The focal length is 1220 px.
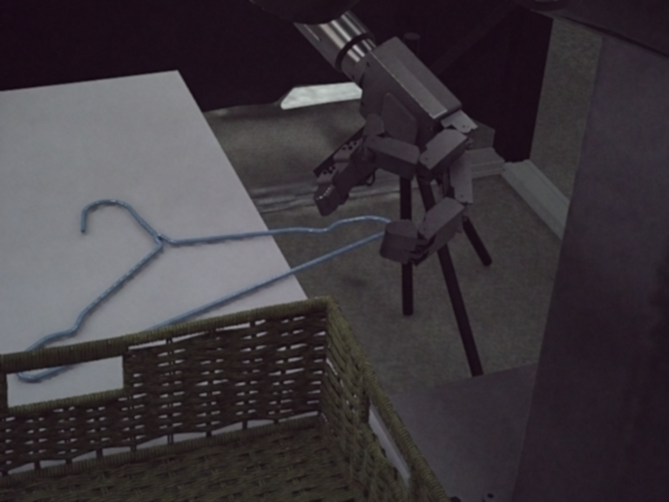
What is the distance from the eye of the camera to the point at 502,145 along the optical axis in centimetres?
250.4

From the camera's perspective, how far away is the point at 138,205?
1184 mm

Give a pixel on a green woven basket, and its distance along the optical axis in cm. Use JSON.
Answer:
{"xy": [375, 469], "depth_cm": 82.6}

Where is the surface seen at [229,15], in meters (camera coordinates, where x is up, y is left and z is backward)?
(0.496, 0.221, -2.574)

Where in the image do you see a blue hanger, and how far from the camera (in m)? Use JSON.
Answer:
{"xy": [86, 310], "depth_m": 1.032}

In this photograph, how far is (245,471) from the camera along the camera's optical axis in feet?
2.91

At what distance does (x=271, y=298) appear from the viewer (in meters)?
1.07

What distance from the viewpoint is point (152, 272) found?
1.09m

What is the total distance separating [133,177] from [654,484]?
57.9 cm

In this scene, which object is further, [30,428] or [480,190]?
[480,190]

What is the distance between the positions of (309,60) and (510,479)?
5.598 feet

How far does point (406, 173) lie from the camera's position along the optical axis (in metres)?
1.11

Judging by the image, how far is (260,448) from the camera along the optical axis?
90.4 centimetres

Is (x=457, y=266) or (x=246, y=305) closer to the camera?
(x=246, y=305)

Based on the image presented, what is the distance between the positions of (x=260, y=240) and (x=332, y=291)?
1.01 m

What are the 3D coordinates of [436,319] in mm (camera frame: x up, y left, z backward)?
(-118, -176, -2102)

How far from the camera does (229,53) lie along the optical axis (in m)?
2.62

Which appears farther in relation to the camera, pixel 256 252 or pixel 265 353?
pixel 256 252

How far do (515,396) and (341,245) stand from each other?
3.221 ft
